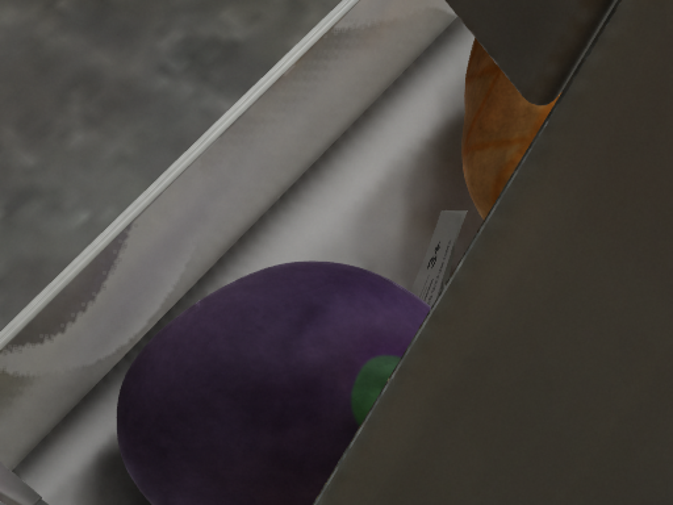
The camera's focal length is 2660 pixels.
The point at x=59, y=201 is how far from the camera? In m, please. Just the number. 1.773
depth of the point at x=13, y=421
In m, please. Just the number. 0.581
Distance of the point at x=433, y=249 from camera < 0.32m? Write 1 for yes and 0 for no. 0
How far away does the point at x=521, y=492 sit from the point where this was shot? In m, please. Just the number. 0.306
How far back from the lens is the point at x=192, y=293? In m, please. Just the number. 0.659
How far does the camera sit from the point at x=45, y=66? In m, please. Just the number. 1.838
